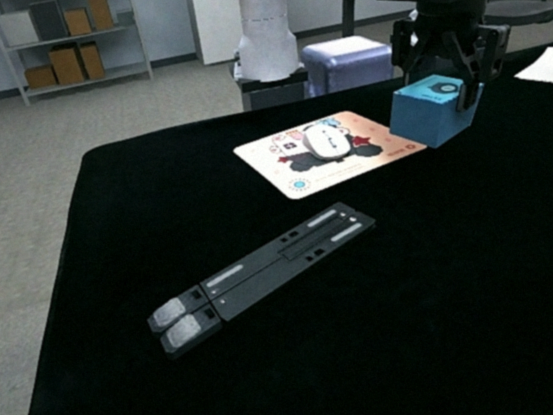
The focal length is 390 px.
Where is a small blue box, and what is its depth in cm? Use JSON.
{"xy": [419, 103], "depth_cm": 50.4}
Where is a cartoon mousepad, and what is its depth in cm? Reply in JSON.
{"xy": [291, 168], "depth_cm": 62.5}
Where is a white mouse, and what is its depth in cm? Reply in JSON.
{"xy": [319, 142], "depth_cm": 63.9}
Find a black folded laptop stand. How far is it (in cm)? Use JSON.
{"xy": [267, 271], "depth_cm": 42.5}
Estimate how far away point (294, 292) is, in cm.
41.2
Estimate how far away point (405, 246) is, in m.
0.448
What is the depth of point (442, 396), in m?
0.305
